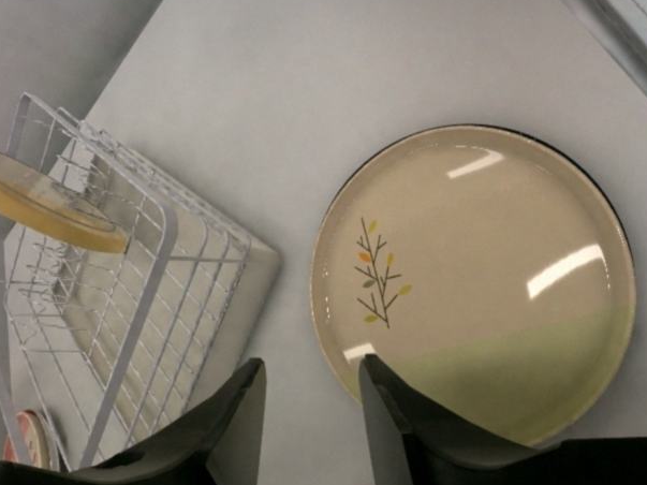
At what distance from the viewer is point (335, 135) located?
0.37 metres

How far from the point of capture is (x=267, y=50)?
44.2 centimetres

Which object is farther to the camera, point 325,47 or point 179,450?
point 325,47

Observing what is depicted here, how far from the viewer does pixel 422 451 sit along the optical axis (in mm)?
71

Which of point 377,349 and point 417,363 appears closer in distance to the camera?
point 417,363

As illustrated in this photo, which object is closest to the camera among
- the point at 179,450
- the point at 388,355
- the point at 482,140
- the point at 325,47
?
the point at 179,450

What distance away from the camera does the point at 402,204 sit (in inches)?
11.45

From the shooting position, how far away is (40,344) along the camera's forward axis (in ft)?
2.47

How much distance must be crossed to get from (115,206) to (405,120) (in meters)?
0.47

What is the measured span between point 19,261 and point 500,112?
1018 millimetres

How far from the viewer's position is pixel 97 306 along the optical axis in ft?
1.95

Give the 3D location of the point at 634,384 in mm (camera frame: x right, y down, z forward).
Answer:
(178, 81, 224)

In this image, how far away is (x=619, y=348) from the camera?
20.0 centimetres

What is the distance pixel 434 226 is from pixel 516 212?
0.05 metres

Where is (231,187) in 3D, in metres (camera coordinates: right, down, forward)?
(-0.108, -0.065, 0.456)

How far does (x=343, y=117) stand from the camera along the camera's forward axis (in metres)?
0.37

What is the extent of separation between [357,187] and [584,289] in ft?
0.55
